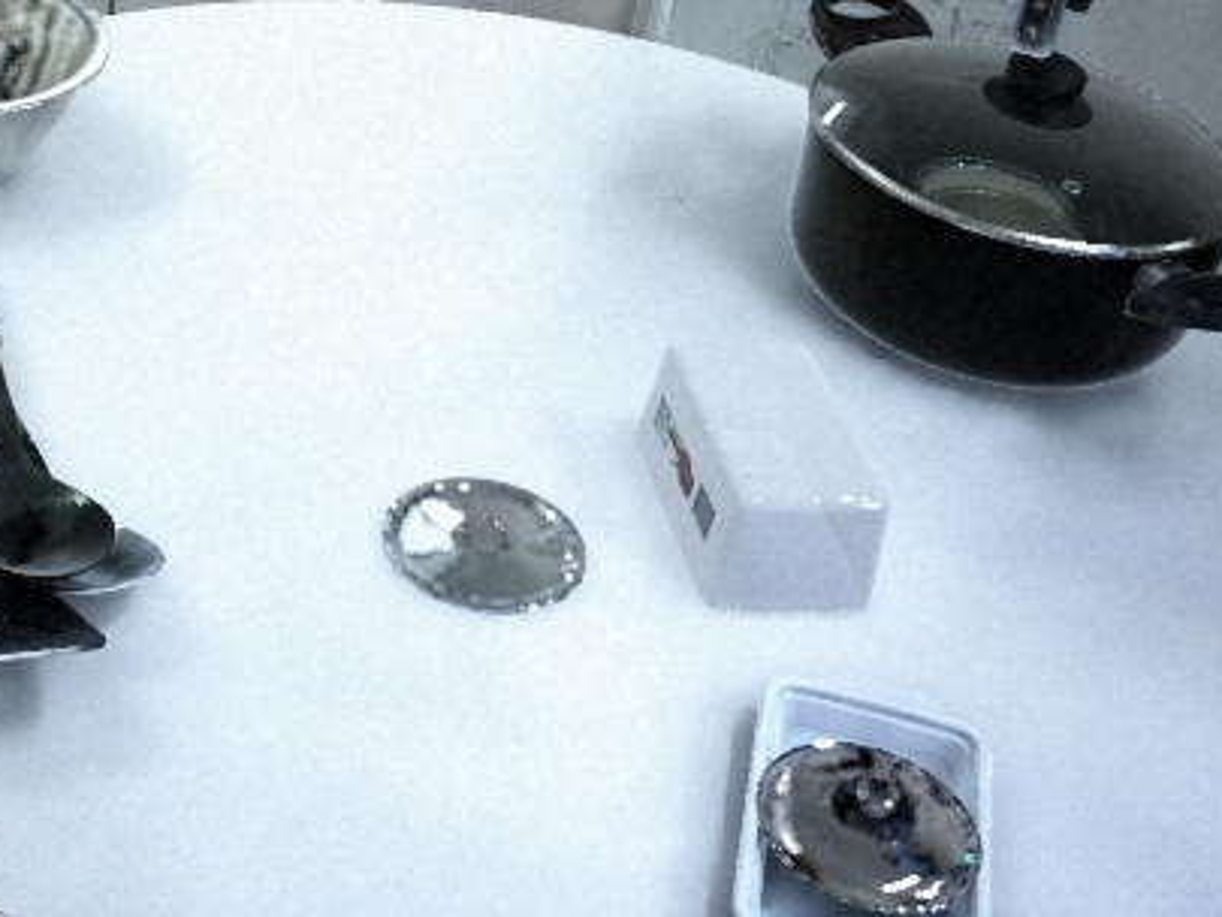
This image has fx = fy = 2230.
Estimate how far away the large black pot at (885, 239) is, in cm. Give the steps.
Physical size ≈ 22.6 cm
Edges: (787, 219), (1188, 330)
Size in the image = √((1188 − 787)² + (330 − 219)²) = 416 px
Distance from the camera = focal length × physical size ÷ size in the image = 2230 × 22.6 ÷ 416 = 121.1 cm
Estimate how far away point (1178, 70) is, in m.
2.507
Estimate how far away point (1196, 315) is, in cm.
112.7
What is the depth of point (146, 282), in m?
1.231
